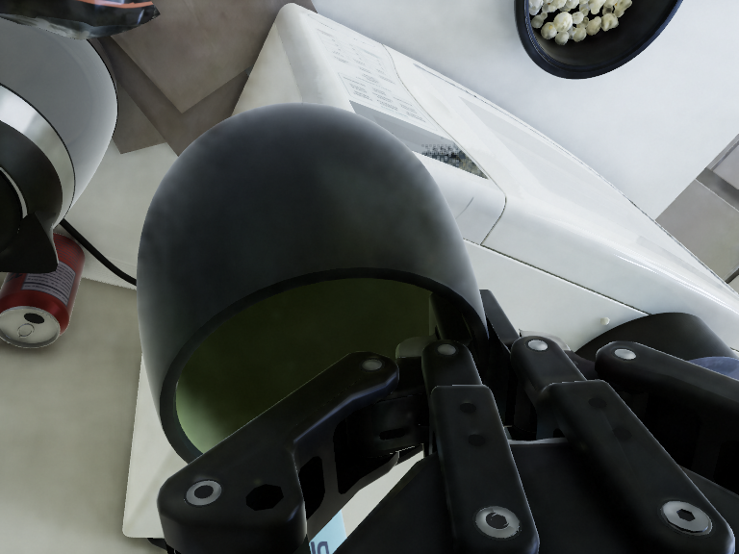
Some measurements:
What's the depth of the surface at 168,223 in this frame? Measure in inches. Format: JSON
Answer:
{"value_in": 5.4}
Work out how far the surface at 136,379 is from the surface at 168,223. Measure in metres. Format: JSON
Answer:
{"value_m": 0.499}
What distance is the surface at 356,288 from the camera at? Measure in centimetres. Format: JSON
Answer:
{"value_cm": 23.1}
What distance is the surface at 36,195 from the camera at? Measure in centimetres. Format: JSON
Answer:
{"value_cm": 34.0}
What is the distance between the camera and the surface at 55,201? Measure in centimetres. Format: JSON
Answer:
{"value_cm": 36.0}
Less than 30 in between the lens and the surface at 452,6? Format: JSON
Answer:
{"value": true}
